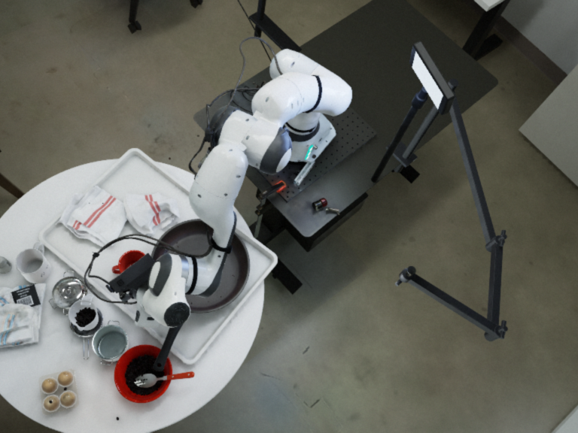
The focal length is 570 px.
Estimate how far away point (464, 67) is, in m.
2.203
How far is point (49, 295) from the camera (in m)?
1.758
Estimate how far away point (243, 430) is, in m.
2.347
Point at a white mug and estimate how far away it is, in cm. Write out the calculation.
Position in the image: (30, 259)
Opposite edges: (25, 249), (45, 279)
Size in pixels = √((45 - 25)² + (279 - 249)²) = 36 px
Real size ≈ 11.5 cm
Depth = focal length · real size / size in pixels = 570 · 11.5 / 36 = 182.1 cm
